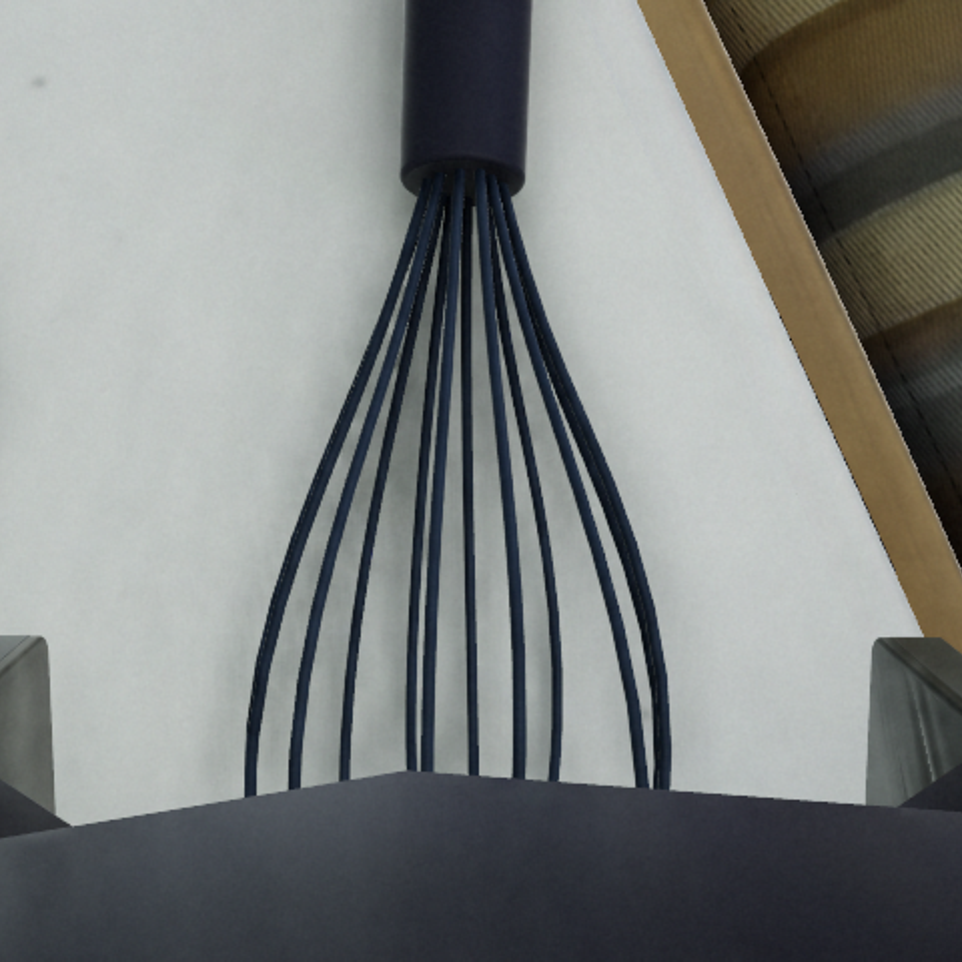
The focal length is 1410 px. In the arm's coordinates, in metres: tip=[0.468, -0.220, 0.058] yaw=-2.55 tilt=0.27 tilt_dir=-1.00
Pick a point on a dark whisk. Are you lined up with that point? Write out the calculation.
Dark whisk: pixel (469, 51)
Where the gripper would land: (456, 691)
Error right in the picture ≈ 0.003 m
Error up in the picture ≈ 0.103 m
Picture right, in the arm's axes = (cos(yaw), sin(yaw)) = (cos(-2.55), sin(-2.55)) = (-0.830, -0.558)
Picture up, in the arm's axes = (-sin(yaw), cos(yaw)) = (0.558, -0.830)
Move = error right × picture right + error up × picture up = 0.003 × (-0.830, -0.558) + 0.103 × (0.558, -0.830) = (0.055, -0.087) m
Target = tip + move = (0.468, -0.220) + (0.055, -0.087) = (0.523, -0.307) m
Length of the move = √(0.055² + (-0.087)²) = 0.103 m
Lined up (within 0.02 m)? 0.103 ≥ 0.02, so no
